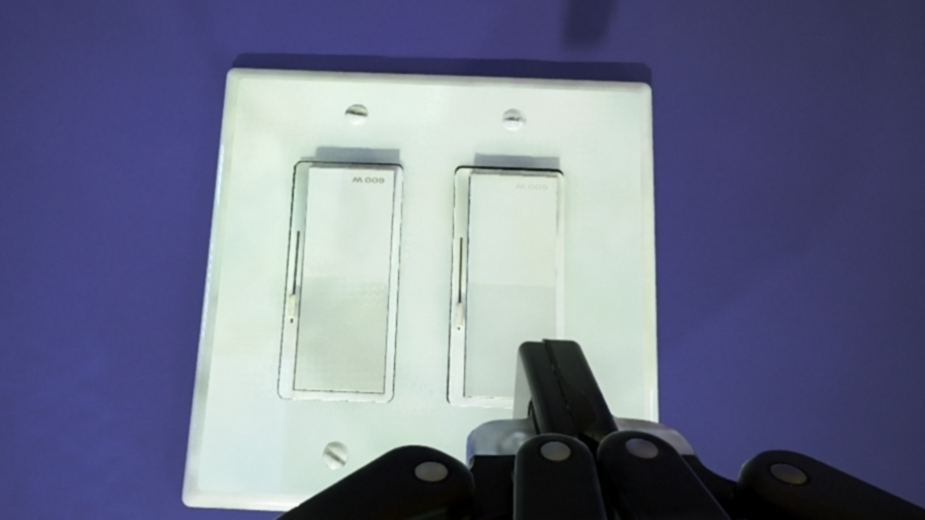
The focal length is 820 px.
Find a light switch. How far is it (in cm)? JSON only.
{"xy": [520, 211], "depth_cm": 23.0}
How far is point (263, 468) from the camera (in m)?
0.217
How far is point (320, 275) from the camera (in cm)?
22.7
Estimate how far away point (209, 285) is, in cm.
22.9
